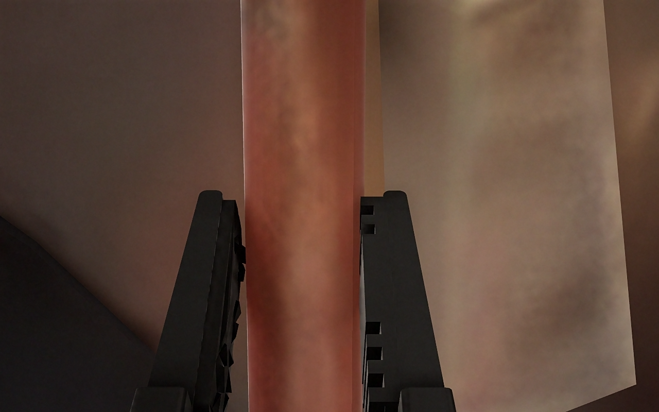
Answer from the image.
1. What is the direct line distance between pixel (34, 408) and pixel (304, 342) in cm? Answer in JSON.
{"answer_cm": 12.3}
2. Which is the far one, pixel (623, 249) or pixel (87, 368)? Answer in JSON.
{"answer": "pixel (87, 368)"}
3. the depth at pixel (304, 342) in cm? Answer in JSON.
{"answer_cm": 11.5}
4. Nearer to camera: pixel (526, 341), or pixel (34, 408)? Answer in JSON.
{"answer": "pixel (526, 341)"}
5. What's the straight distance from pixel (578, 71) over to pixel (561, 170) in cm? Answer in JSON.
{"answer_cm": 1.7}
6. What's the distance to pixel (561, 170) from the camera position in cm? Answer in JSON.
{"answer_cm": 12.8}
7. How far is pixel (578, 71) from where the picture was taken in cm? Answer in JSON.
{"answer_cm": 12.5}
